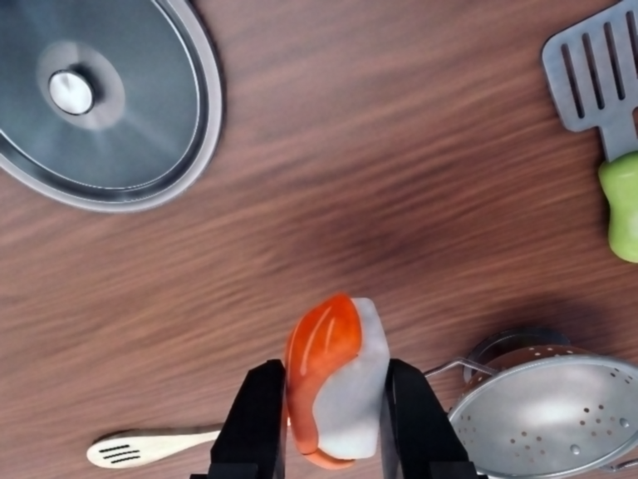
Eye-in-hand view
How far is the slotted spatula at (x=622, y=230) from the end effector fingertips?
approx. 12.7 cm

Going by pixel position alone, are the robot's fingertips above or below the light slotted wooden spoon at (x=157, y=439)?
above

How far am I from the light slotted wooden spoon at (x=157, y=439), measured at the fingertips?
approx. 17.5 cm

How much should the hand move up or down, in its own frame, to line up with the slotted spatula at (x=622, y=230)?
up 2.7 cm

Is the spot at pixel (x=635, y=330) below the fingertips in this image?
no

